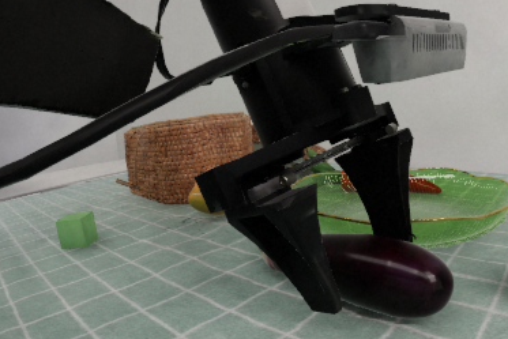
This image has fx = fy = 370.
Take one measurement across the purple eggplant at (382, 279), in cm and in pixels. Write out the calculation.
Actual span ~ 4.2 cm
Edge pixels: (376, 311), (392, 238)
Span in pixels = sqrt((392 - 376)**2 + (311 - 238)**2) = 75 px
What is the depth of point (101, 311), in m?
0.23
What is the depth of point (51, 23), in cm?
6.1
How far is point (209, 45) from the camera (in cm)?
104.9
